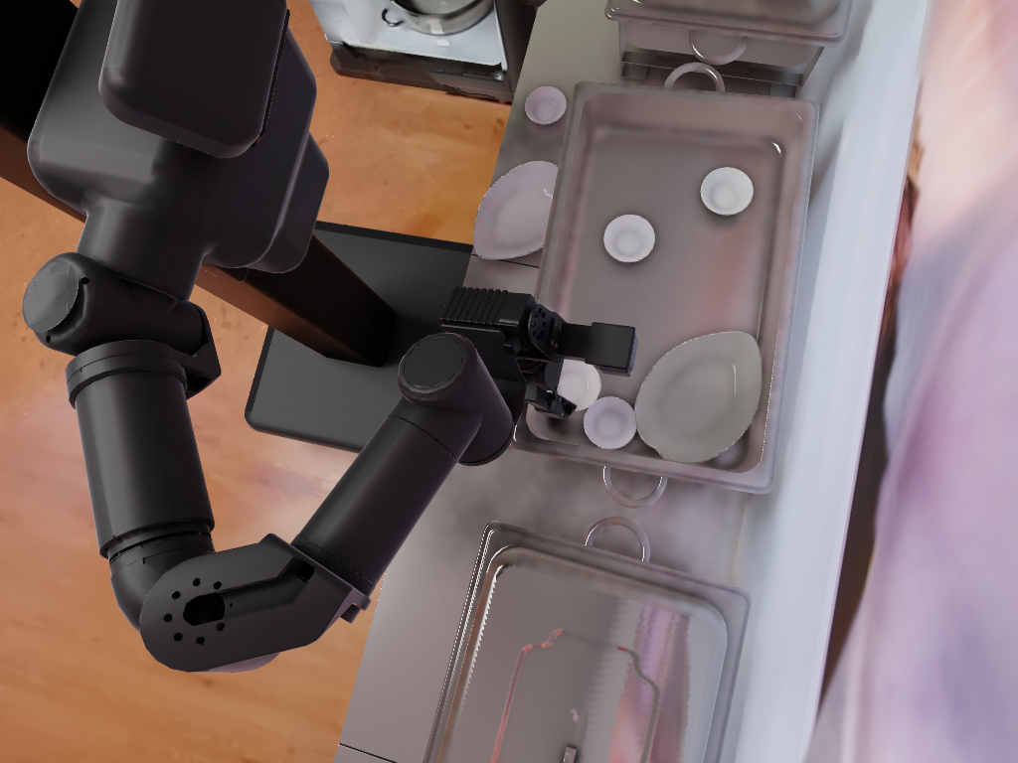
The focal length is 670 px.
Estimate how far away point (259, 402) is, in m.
1.68
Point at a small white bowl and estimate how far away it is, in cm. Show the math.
Location: (726, 181)
Edges: (701, 190), (753, 190)
Size in pixels = 753 - 701 = 52 px
Real size ≈ 7.0 cm
Distance from the camera = focal length * real size / size in pixels = 670 * 7.0 / 52 = 90.2 cm
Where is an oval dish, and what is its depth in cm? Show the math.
Location: (723, 381)
Edges: (698, 337), (698, 462)
Size in pixels = 462 - 337 = 125 px
Real size ≈ 16.7 cm
Distance from the camera = focal length * real size / size in pixels = 670 * 16.7 / 125 = 89.5 cm
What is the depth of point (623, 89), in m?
0.93
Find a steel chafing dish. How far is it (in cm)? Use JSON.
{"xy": [713, 586], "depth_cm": 80.0}
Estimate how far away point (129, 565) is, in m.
0.50
